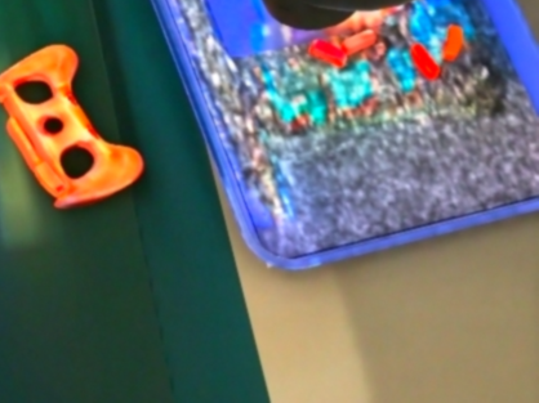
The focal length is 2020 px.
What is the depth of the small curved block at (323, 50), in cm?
175.4
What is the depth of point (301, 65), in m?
1.746
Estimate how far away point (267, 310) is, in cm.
163.3
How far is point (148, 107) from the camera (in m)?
1.720
